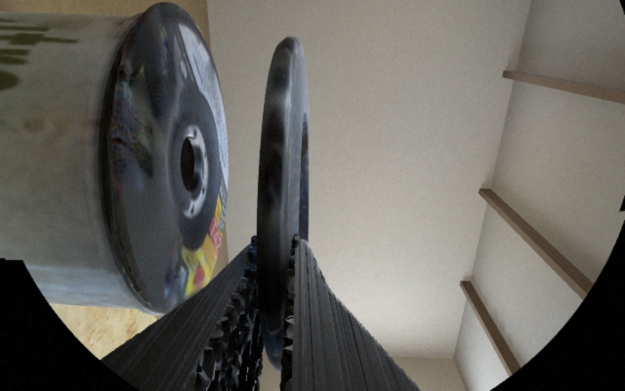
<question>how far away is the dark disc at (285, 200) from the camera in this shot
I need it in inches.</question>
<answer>3.4</answer>
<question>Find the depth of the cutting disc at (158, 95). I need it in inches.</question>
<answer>4.3</answer>
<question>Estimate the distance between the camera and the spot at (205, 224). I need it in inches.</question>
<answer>6.2</answer>
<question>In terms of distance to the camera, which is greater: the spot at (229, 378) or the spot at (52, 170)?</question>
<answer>spot at (52, 170)</answer>
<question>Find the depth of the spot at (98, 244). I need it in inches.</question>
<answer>3.7</answer>
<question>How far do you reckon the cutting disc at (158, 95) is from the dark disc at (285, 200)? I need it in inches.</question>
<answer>2.1</answer>
